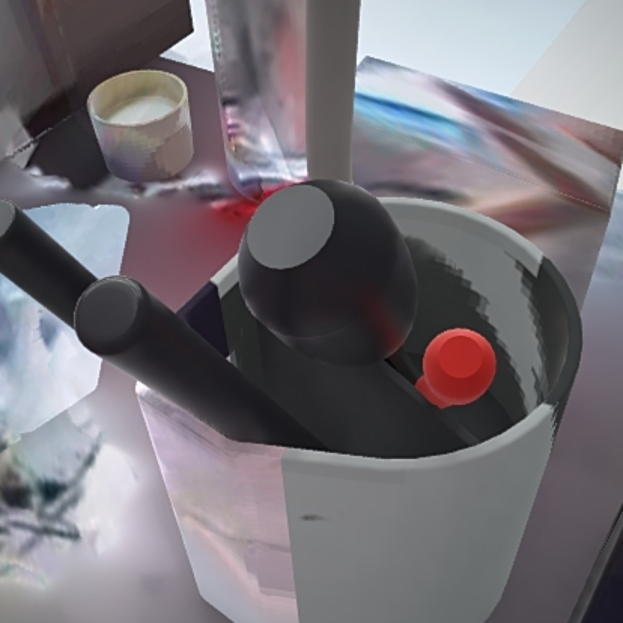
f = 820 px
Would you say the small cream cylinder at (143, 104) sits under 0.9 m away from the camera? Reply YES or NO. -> YES.
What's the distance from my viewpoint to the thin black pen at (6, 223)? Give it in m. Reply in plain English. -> 0.151 m from the camera.
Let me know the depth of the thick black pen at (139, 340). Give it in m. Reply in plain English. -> It's roughly 0.131 m from the lens.
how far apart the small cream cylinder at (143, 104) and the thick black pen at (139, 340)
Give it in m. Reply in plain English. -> Around 0.379 m, point to point.
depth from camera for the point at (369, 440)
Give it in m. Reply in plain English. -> It's 0.237 m away.
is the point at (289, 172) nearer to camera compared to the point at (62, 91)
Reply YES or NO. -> YES.
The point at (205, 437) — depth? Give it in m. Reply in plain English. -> 0.197 m, roughly.
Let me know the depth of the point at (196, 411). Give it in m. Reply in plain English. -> Maybe 0.166 m.
